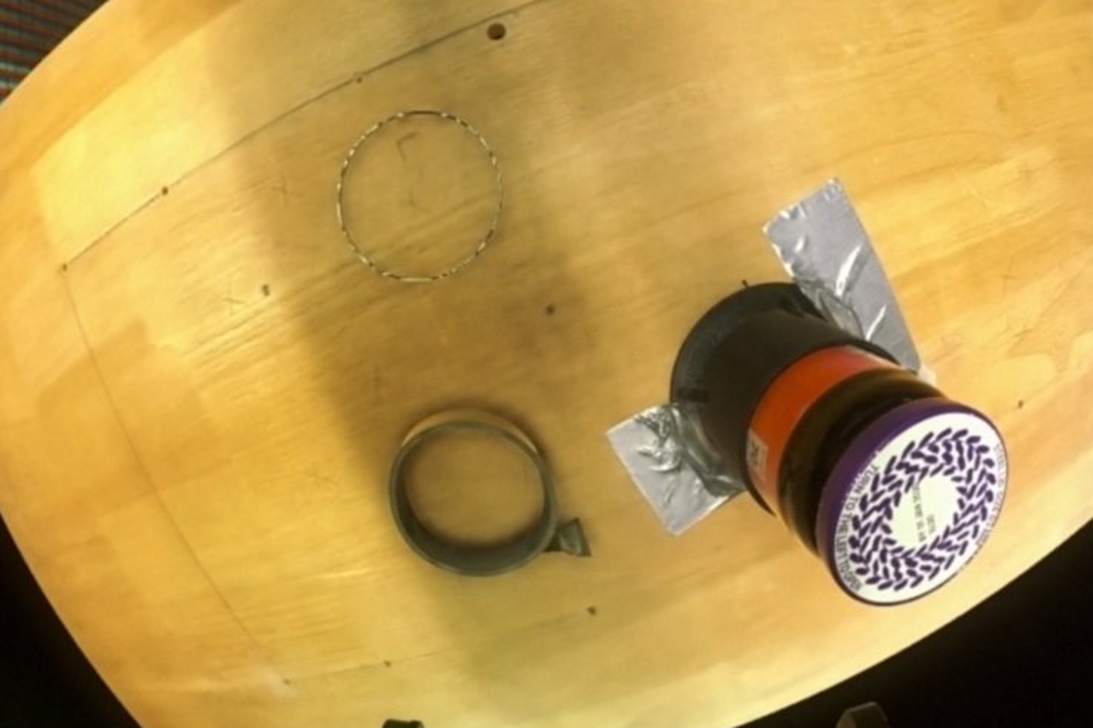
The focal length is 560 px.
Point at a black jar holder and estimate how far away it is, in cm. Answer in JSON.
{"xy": [711, 380], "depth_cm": 24.4}
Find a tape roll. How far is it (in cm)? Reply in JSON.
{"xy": [521, 555], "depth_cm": 25.7}
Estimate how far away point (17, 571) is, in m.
0.29
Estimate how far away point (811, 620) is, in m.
0.29
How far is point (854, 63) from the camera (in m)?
0.25
